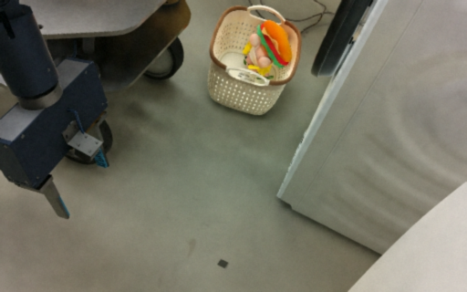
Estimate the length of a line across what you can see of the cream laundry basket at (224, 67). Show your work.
Actual size ≈ 23.1 cm
Opposite edges: (209, 44), (295, 72)
Size in pixels = √((295 - 209)² + (72 - 44)²) = 90 px
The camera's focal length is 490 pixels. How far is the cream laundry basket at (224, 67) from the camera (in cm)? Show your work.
Depth = focal length · actual size / size in pixels = 490 · 23.1 / 90 = 125.8 cm
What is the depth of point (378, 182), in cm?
98.1
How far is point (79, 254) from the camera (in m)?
0.974
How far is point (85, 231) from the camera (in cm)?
100.8
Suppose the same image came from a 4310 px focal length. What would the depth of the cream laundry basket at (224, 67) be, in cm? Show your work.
Depth = focal length · actual size / size in pixels = 4310 · 23.1 / 90 = 1106.2 cm
